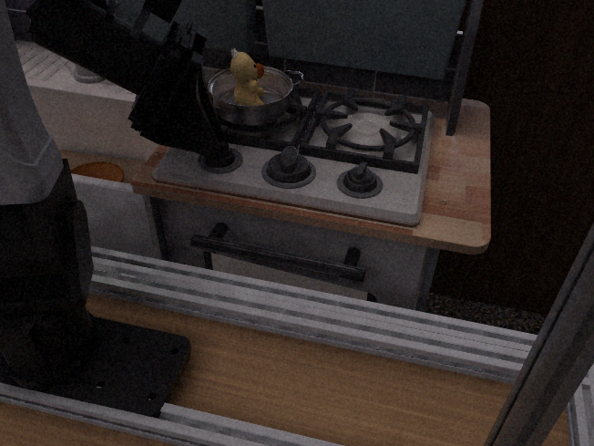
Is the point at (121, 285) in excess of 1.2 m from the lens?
No
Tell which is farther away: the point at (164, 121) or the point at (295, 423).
point at (164, 121)
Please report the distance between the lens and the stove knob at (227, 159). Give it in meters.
0.620
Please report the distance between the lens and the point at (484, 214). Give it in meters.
0.593
